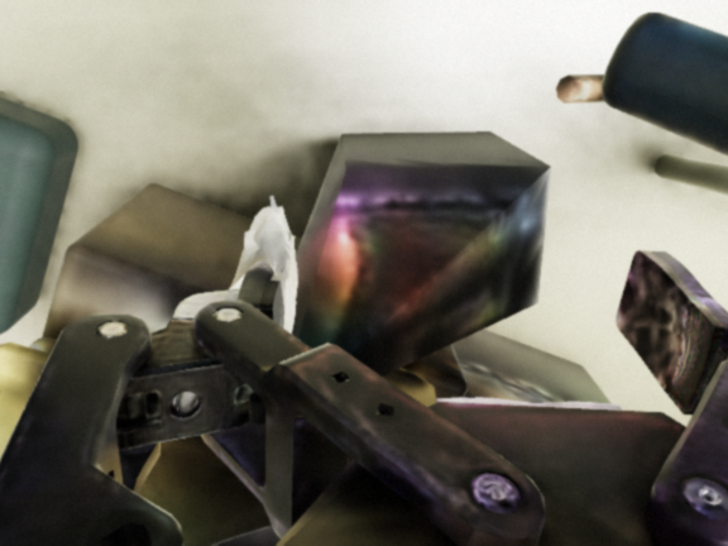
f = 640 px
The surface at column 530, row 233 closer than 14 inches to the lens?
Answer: yes
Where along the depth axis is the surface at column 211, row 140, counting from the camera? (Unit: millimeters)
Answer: Estimated at 261 millimeters.
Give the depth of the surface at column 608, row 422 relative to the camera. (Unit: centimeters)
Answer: Maybe 9.8 centimeters.
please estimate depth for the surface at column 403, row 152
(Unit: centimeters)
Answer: Approximately 21.8 centimeters.
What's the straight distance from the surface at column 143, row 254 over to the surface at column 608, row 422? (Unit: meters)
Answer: Roughly 0.145 meters in a straight line.
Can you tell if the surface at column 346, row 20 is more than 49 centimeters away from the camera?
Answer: no
